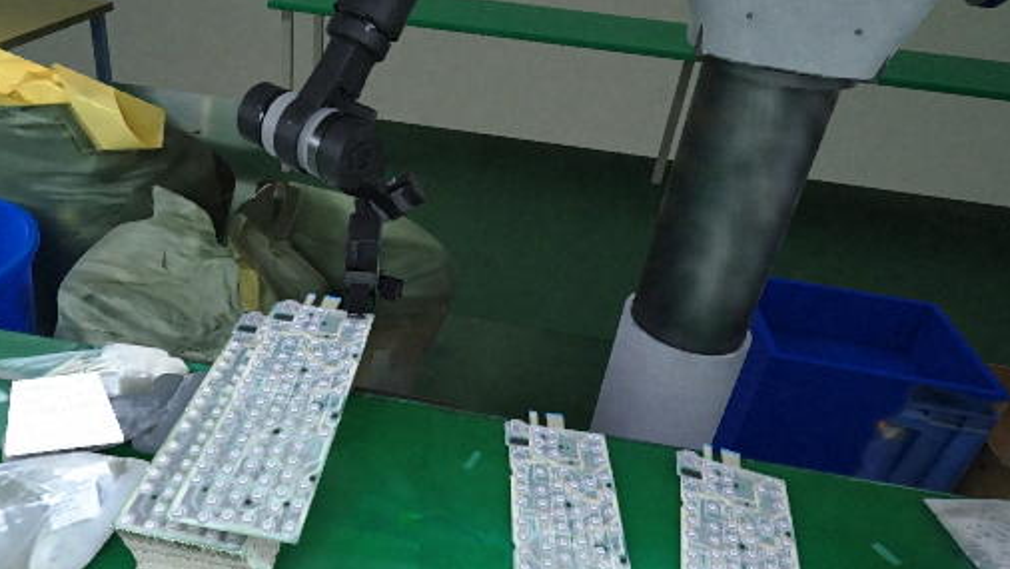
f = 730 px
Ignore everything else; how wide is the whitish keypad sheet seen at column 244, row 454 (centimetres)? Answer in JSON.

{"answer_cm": 12.0}

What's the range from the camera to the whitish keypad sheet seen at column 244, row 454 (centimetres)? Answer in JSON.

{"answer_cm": 71.4}

